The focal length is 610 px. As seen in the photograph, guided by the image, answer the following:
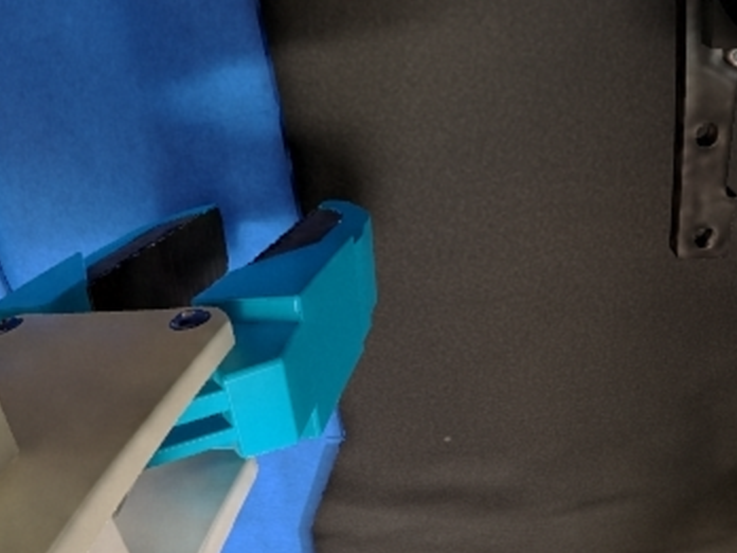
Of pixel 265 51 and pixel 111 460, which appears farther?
pixel 265 51

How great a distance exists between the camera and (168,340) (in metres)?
0.10

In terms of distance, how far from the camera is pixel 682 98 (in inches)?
7.58

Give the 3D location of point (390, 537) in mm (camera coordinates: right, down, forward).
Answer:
(10, 158, 348)

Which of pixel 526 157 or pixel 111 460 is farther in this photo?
pixel 526 157

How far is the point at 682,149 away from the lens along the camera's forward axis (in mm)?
201

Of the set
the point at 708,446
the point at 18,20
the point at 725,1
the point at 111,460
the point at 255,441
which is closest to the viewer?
the point at 111,460

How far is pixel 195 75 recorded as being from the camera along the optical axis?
7.96 inches

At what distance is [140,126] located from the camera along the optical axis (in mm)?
212

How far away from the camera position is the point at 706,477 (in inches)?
12.44

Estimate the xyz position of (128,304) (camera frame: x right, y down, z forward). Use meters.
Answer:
(-0.065, 0.005, 0.157)

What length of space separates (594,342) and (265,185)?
0.523ft

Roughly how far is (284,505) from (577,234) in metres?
0.22

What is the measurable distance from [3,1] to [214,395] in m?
0.19

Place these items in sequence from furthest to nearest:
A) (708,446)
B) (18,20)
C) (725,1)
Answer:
(708,446) > (18,20) > (725,1)

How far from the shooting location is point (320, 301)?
122 millimetres

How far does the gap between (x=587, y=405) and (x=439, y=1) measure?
0.668 feet

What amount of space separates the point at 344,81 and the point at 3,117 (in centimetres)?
13.4

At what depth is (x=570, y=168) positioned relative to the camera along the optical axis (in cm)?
22.0

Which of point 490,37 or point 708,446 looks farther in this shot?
point 708,446

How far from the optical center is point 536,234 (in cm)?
23.6

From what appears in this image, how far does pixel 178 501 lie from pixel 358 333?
0.218 ft

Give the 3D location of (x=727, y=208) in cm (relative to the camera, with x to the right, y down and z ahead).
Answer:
(13.9, -3.2, 21.1)
